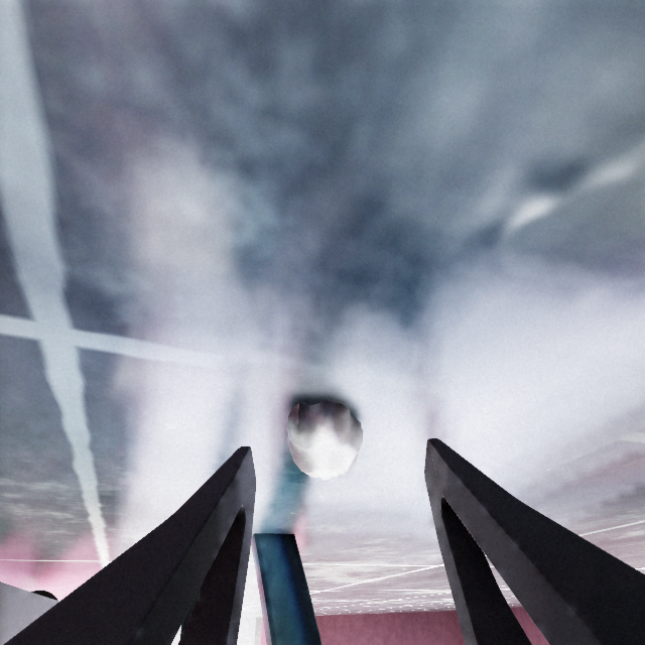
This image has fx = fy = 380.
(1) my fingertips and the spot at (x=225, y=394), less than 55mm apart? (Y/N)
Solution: Y
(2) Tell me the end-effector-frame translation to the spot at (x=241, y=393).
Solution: Expressed in the hand's own frame, the displacement to the spot at (x=241, y=393) is 30mm to the left, 10mm up and 18mm forward.
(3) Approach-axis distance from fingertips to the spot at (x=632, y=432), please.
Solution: The gripper's remaining advance to be level with the spot at (x=632, y=432) is 40mm.
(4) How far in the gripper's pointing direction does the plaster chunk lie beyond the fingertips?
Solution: In the gripper's forward direction, the gap from the tips to the plaster chunk measures 16mm.
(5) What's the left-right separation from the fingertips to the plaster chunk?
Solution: The left/right displacement of the plaster chunk relative to the tool tip is 3mm to the left.
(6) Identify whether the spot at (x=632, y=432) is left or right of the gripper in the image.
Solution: The lateral correction needed for the spot at (x=632, y=432) is to the right.
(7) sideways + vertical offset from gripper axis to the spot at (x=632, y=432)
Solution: To line the gripper up with the spot at (x=632, y=432) in its own frame, it should move 122mm to the right and 26mm down.
